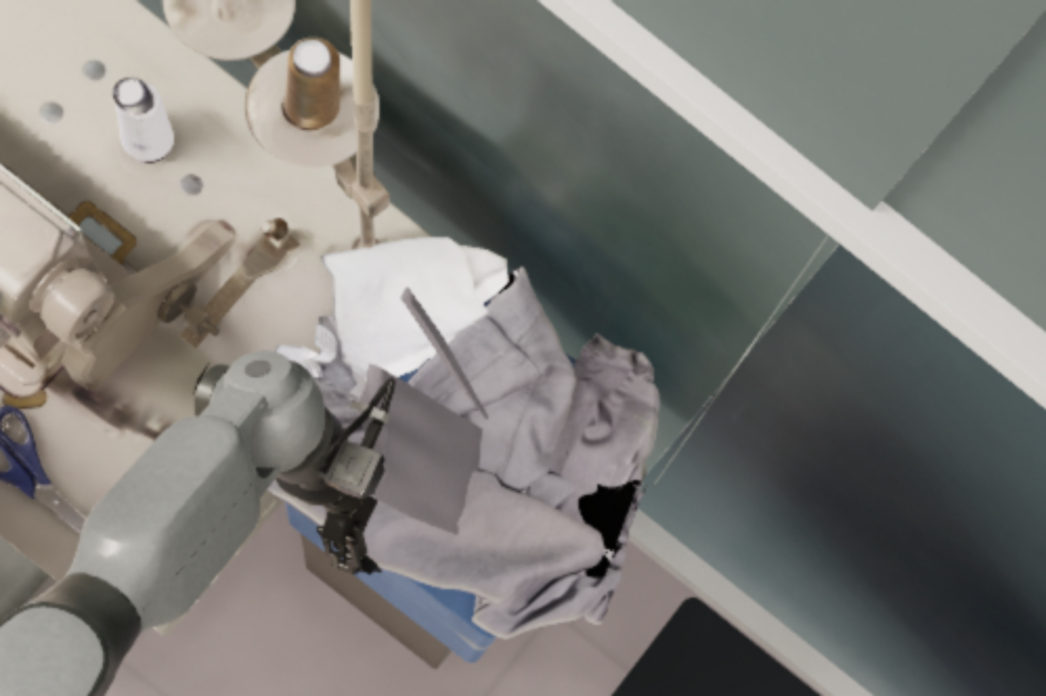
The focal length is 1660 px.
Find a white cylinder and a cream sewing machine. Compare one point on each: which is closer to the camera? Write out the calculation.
White cylinder: at (145, 135), depth ≈ 170.0 cm
Cream sewing machine: at (61, 296), depth ≈ 151.9 cm
Depths: 151.9 < 170.0
Closer: cream sewing machine
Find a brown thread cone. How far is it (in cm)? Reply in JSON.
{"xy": [302, 101], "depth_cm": 154.5}
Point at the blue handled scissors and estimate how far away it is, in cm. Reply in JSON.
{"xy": [72, 516], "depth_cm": 167.9}
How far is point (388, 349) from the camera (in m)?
1.767
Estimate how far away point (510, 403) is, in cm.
177.9
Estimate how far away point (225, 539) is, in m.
1.332
